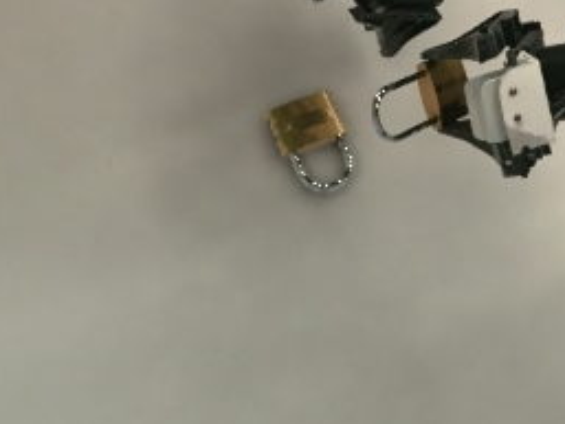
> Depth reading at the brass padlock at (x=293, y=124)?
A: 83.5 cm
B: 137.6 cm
A
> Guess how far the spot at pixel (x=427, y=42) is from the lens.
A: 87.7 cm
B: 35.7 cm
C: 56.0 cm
A
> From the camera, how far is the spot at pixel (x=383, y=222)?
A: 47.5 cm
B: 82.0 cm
B
